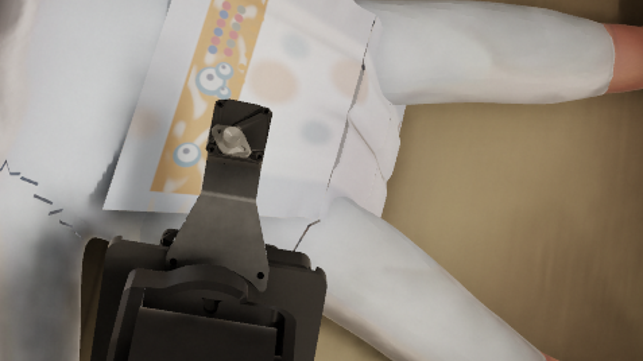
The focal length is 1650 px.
the point at <19, 313> depth estimate:
83.0 centimetres
the point at <258, 132> or the point at <434, 14> in front:
the point at <258, 132>
far object the point at <109, 261> vs the point at <477, 181>:
the point at <477, 181>
straight-line distance the point at <434, 14> to the point at <19, 313>:
28.0 centimetres
real distance the point at <109, 261> to the point at <477, 181>:
28.0 centimetres
the point at <128, 287> z distance from camera:
70.1 centimetres
